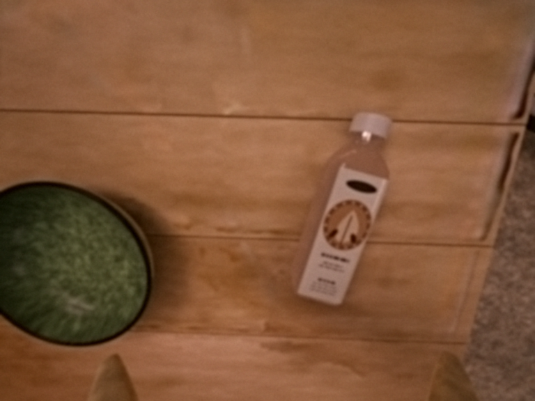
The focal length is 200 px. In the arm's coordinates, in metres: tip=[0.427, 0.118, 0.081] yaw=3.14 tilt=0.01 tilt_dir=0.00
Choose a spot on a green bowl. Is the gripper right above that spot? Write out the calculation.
Green bowl: at (60, 262)
Going straight down, the gripper lands at: (273, 233)
Gap right in the image ≈ -0.283 m
Gap up in the image ≈ -0.038 m
Image right, in the arm's axes = (cos(yaw), sin(yaw)) = (cos(3.14), sin(3.14)) = (-1.000, 0.002)
Image up, in the arm's axes = (-sin(yaw), cos(yaw)) = (-0.002, -1.000)
Move = gap right × image right + gap up × image up = -0.283 × (-1.000, 0.002) + (-0.038) × (-0.002, -1.000) = (0.283, 0.037) m
New position = tip + move = (0.427, 0.118) + (0.283, 0.037) = (0.710, 0.155) m
Distance to move = √(0.283² + 0.037²) = 0.285 m
Lined up (within 0.02 m)? 0.285 ≥ 0.02, so no
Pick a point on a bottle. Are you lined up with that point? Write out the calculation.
Bottle: at (360, 175)
Going straight down, the gripper lands at: (273, 233)
Gap right in the image ≈ 0.081 m
Gap up in the image ≈ 0.080 m
Image right, in the arm's axes = (cos(yaw), sin(yaw)) = (cos(3.14), sin(3.14)) = (-1.000, 0.002)
Image up, in the arm's axes = (-sin(yaw), cos(yaw)) = (-0.002, -1.000)
Move = gap right × image right + gap up × image up = 0.081 × (-1.000, 0.002) + 0.080 × (-0.002, -1.000) = (-0.081, -0.080) m
New position = tip + move = (0.427, 0.118) + (-0.081, -0.080) = (0.346, 0.038) m
Distance to move = √((-0.081)² + (-0.080)²) = 0.114 m
Lined up (within 0.02 m)? 0.114 ≥ 0.02, so no
